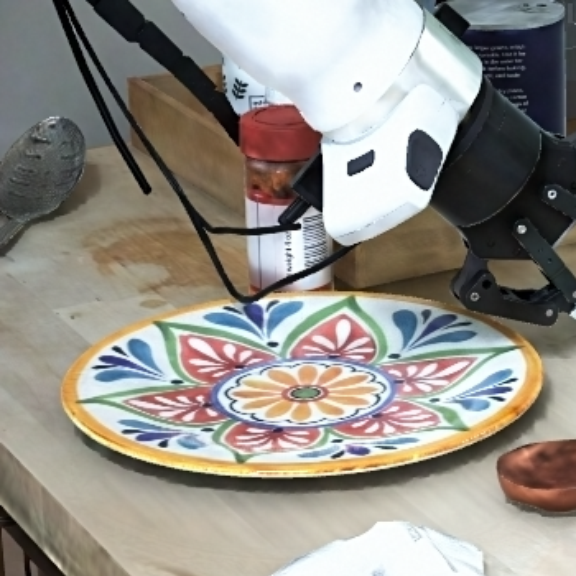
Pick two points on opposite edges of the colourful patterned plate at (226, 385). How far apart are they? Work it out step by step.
Actual span ≈ 26.6 cm
Opposite edges: (62, 384), (542, 384)
Span in pixels = 542 - 62 = 480 px
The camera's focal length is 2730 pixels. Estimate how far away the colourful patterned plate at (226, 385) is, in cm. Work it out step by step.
Depth = focal length * actual span / span in pixels = 2730 * 26.6 / 480 = 151.3 cm
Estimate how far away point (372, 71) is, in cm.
143.5
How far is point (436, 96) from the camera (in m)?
1.449
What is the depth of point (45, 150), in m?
1.881
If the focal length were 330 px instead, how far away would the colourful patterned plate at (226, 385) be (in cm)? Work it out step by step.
Depth = focal length * actual span / span in pixels = 330 * 26.6 / 480 = 18.3 cm
